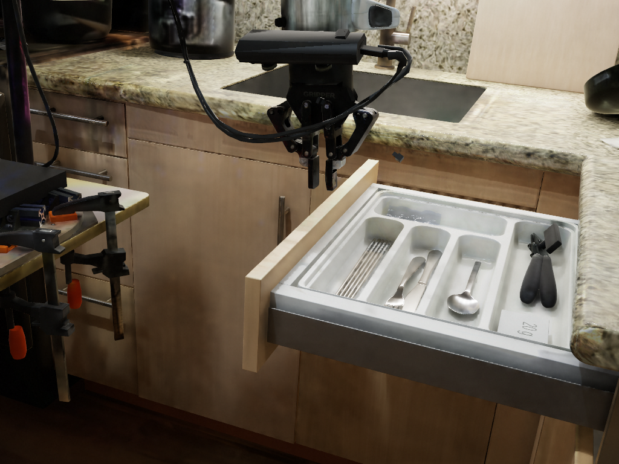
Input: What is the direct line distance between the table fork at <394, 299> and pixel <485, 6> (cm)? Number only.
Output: 100.5
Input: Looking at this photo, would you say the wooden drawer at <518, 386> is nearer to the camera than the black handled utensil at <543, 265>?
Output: yes
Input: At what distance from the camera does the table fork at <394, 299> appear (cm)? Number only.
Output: 82.4
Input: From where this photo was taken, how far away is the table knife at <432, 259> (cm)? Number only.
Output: 93.0
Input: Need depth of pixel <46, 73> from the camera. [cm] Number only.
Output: 141.5
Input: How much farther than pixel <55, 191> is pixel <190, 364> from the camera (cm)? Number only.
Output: 53.2
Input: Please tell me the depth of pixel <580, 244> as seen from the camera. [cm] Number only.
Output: 77.0
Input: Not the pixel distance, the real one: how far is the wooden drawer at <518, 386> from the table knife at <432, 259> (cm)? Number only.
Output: 28.5
